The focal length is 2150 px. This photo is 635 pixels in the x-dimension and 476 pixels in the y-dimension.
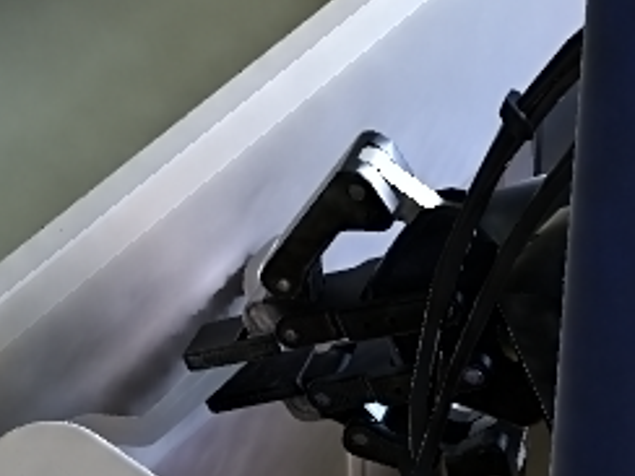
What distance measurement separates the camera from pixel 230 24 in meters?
0.919

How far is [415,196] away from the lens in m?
0.665

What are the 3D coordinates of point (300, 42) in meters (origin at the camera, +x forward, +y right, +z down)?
(0.742, -0.006, -0.067)

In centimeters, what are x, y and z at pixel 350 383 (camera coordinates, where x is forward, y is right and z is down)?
(70.0, 1.1, 4.7)

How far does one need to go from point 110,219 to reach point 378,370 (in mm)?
98

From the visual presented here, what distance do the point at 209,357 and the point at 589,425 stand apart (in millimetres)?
362

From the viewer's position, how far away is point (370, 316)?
0.678m

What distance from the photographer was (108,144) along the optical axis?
2.852 ft

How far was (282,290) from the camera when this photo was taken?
0.689 metres

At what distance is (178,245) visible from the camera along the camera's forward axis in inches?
28.21

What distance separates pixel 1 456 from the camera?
23.64 inches

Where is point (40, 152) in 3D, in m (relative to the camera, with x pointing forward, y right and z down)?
(0.867, -0.111, -0.034)

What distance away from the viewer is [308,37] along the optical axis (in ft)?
2.441

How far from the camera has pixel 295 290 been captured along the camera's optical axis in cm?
68.7
